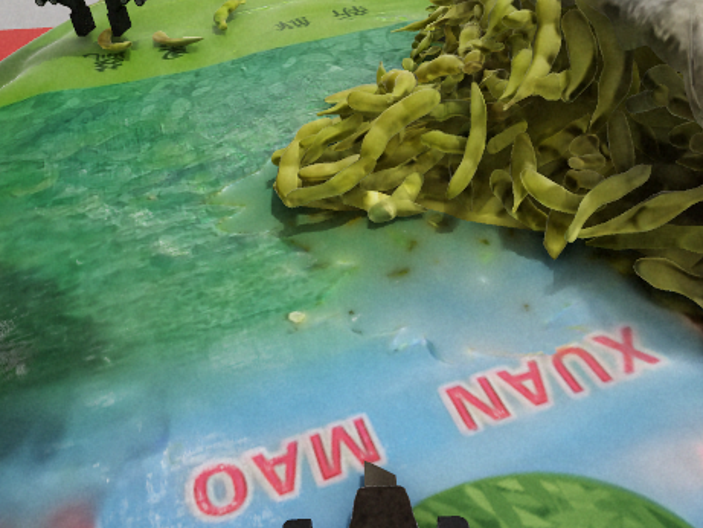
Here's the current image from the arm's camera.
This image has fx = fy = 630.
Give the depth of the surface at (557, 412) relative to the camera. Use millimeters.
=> Approximately 219 mm
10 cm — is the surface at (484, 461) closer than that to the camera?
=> Nope
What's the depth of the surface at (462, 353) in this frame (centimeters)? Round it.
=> Approximately 24 cm
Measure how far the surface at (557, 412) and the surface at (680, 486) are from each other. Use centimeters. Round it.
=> Approximately 4 cm
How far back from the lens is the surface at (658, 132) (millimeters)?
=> Approximately 270 mm
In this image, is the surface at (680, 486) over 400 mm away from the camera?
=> Nope
